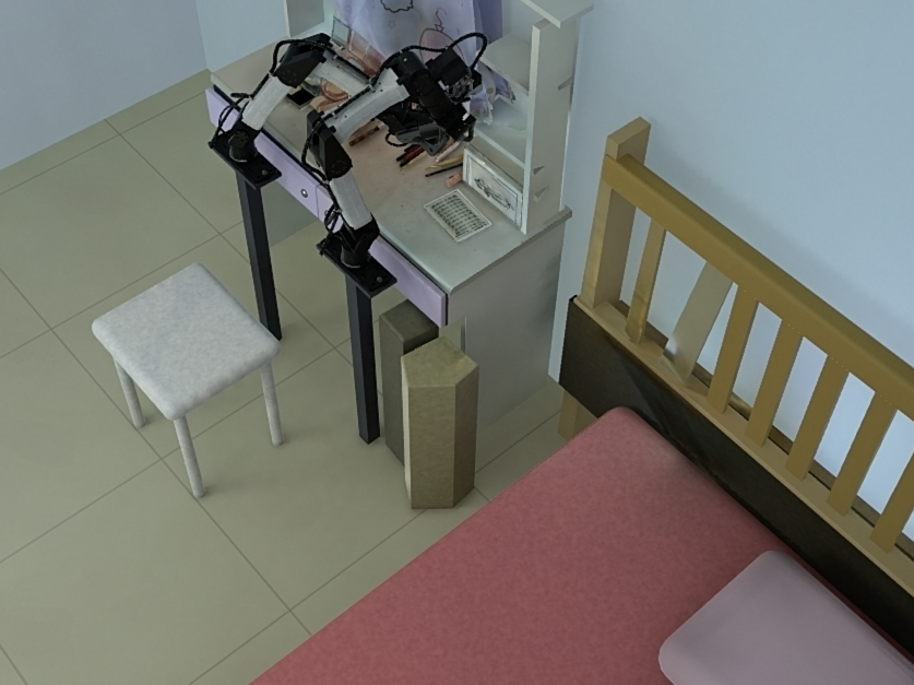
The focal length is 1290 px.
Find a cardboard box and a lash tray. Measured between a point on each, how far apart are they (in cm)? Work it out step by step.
Cardboard box: at (438, 458), depth ≈ 329.5 cm
Lash tray: at (457, 205), depth ≈ 318.9 cm
Difference across the image ≈ 63.9 cm
Depth difference = 329.5 - 318.9 = 10.6 cm
Straight-line distance = √(difference across the image² + depth difference²) = √(63.9² + 10.6²) = 64.8 cm
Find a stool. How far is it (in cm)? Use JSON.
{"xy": [204, 356], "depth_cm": 322.3}
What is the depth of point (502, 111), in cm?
310.6
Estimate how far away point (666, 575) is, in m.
2.902
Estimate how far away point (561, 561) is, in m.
2.916
